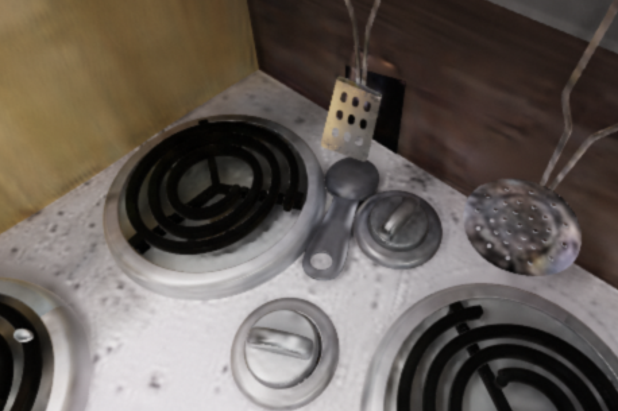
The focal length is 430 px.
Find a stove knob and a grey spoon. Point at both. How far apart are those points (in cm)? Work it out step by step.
Stove knob: at (401, 223), depth ≈ 25.1 cm
Grey spoon: at (346, 182), depth ≈ 28.0 cm
Gap in the image plane ≈ 3.9 cm
Depth gap = 28.0 - 25.1 = 2.9 cm
Distance = sqrt(gap in the image plane^2 + depth gap^2) = sqrt(3.9^2 + 2.9^2) = 4.9 cm
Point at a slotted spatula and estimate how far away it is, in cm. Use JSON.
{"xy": [344, 148], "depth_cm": 22.4}
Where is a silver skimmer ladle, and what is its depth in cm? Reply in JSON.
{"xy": [537, 223], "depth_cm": 17.8}
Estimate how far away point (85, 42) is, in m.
0.24
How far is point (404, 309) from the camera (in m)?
0.24
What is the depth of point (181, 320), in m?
0.23
